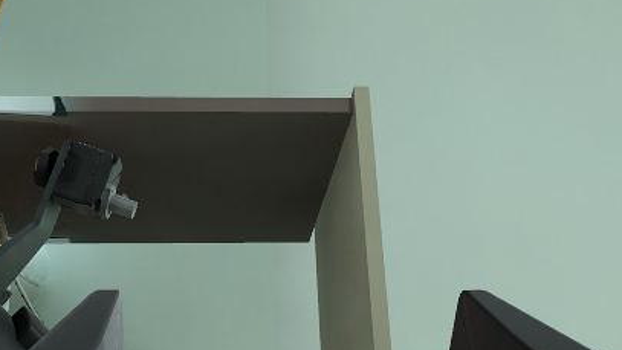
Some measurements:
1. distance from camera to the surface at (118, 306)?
~0.10 m.
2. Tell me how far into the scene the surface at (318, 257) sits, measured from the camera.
~1.38 m.
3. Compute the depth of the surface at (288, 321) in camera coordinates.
~1.79 m.
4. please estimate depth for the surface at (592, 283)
~1.90 m.
